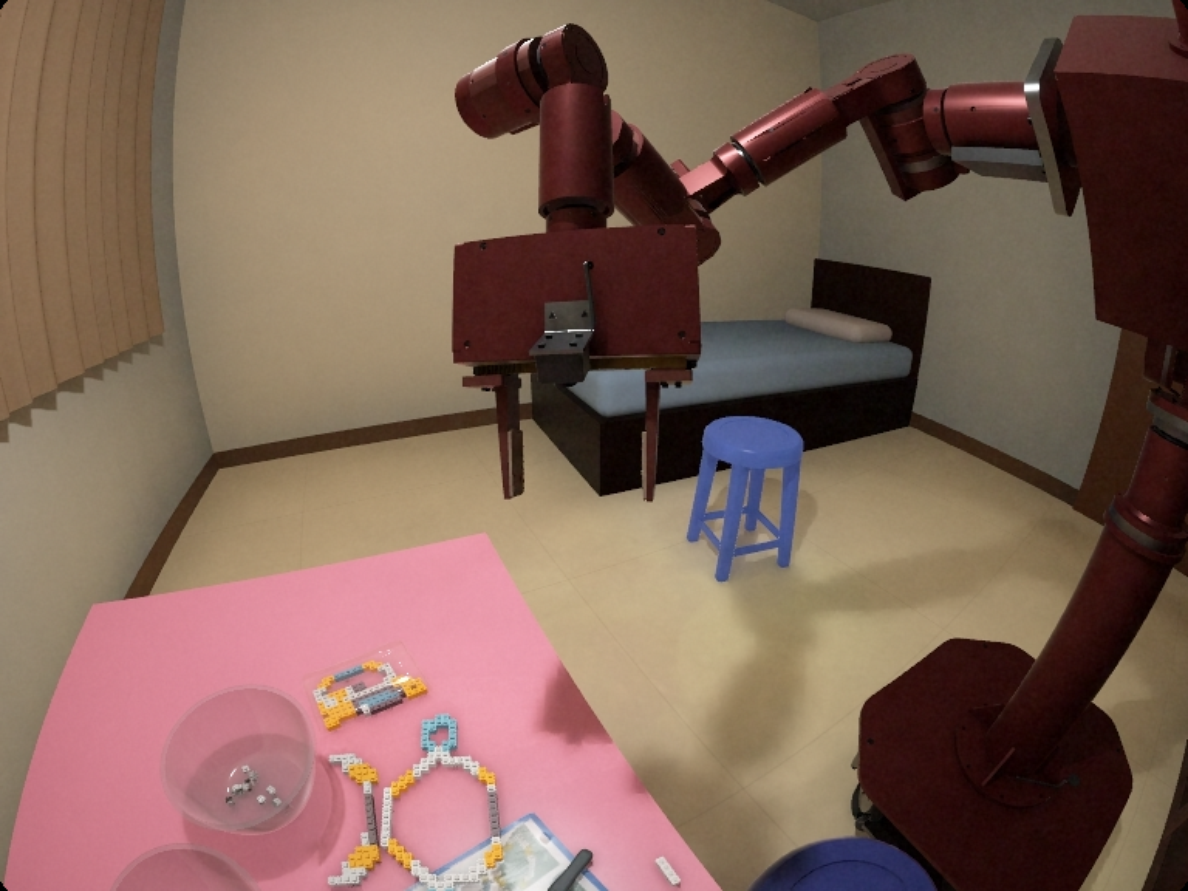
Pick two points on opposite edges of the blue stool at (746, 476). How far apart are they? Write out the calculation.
True size ≈ 43.3 cm
Opposite edges: (737, 556), (753, 416)
Size in the image = √((753 − 737)² + (556 − 416)²) = 141 px
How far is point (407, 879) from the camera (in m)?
0.241
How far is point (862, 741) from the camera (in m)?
0.665
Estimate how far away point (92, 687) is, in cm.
31.4
